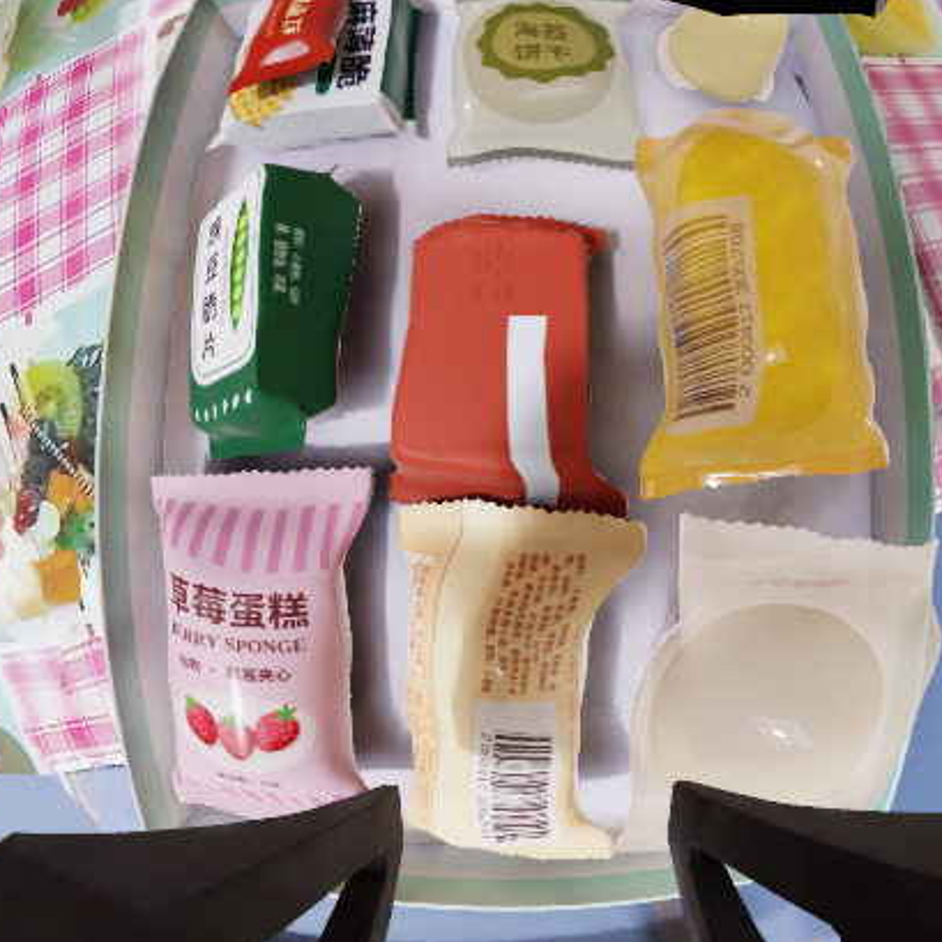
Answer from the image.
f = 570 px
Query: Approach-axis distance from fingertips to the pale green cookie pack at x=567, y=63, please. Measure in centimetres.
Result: About 3.8 cm along the axis.
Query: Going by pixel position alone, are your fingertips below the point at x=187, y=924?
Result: No.
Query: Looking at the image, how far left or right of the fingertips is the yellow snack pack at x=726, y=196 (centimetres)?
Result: Probably 4.4 cm right.
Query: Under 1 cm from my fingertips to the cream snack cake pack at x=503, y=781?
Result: No.
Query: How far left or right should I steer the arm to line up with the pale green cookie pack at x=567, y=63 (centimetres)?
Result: Around 1.1 cm right.
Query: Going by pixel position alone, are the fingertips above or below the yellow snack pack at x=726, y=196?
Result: The fingertips appear below the yellow snack pack at x=726, y=196 in the camera image.
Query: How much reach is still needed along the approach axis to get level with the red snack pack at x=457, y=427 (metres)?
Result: Around 0.032 m forward.
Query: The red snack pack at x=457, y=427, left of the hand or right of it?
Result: Should be left.
